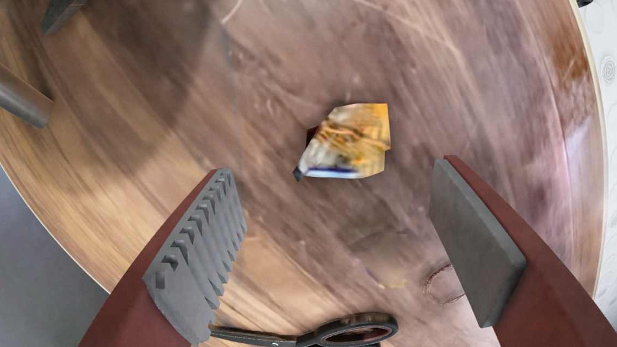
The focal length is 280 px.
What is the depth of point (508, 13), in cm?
8.0
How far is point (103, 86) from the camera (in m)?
0.088
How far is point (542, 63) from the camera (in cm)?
9.0
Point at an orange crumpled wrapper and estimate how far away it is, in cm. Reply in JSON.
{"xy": [352, 155], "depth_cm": 10.3}
